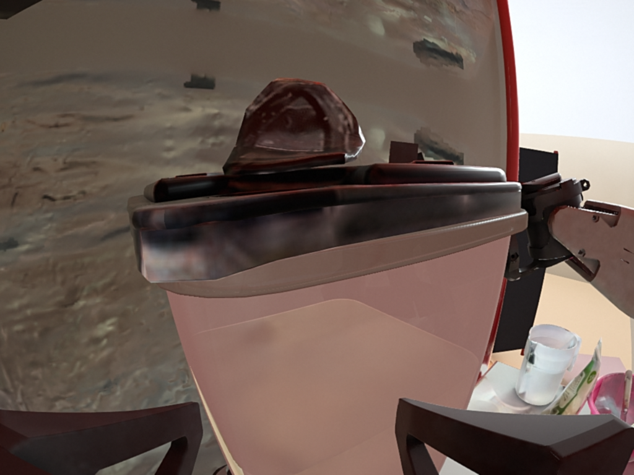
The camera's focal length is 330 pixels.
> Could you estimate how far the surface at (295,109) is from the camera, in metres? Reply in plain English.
The depth of the surface at (295,109) is 0.147 metres.
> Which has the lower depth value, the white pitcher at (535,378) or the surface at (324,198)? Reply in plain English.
Depth-wise, of the white pitcher at (535,378) and the surface at (324,198), the nearer is the surface at (324,198).
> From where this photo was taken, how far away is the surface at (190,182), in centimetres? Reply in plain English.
Along the camera's viewing axis, the surface at (190,182) is 9.5 centimetres out.
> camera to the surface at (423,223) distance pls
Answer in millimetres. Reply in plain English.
Seen from the camera, the surface at (423,223) lies at a depth of 81 millimetres.
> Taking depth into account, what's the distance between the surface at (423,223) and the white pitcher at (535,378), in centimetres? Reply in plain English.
The surface at (423,223) and the white pitcher at (535,378) sit about 73.7 centimetres from each other.
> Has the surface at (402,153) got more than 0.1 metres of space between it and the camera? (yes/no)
Yes.
